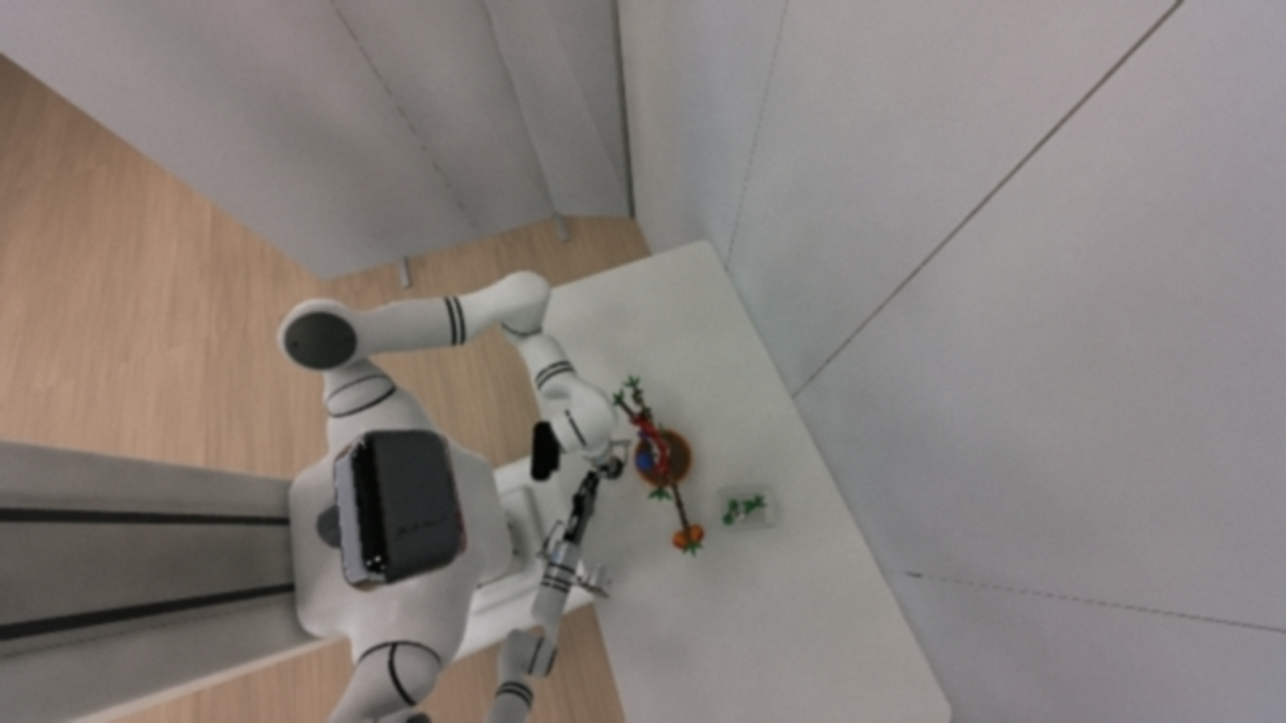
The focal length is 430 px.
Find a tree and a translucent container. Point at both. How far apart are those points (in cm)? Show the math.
Tree: at (680, 456), depth ≈ 97.1 cm
Translucent container: at (758, 517), depth ≈ 95.0 cm
Offset in the image plane ≈ 21.6 cm
Depth offset = 97.1 - 95.0 = 2.1 cm
Distance = √(offset in the image plane² + depth offset²) = √(21.6² + 2.1²) = 21.7 cm
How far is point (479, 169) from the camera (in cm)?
181.6
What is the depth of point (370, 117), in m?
1.488
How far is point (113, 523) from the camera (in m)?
0.349
